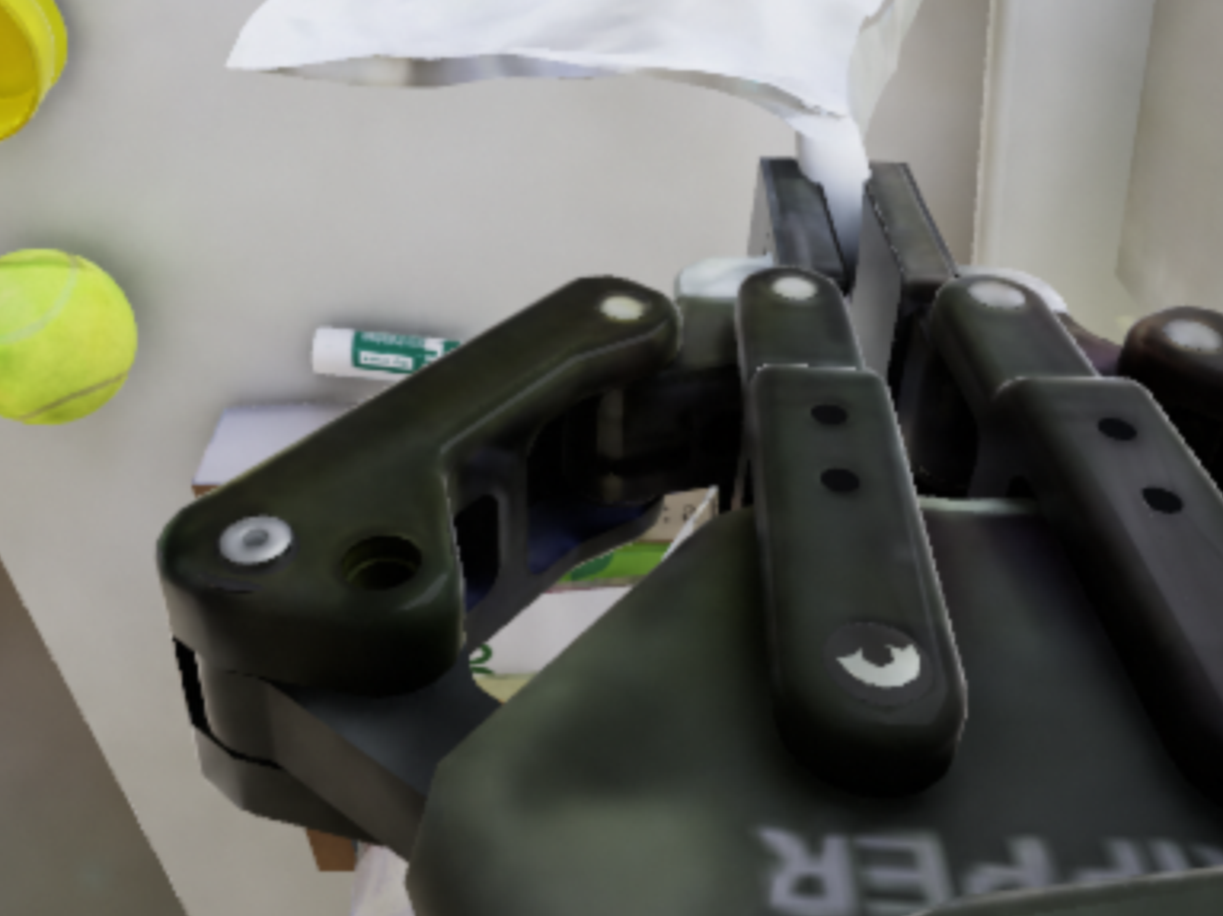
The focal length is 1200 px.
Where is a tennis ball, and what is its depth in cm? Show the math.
Location: (62, 365)
Opposite edges: (41, 248), (41, 424)
Size in pixels = 424 - 248 = 176 px
True size ~ 6.3 cm
Distance = focal length * true size / size in pixels = 1200 * 6.3 / 176 = 43.0 cm
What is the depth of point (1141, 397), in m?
0.103
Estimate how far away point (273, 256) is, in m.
0.456
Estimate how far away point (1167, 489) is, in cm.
9.2
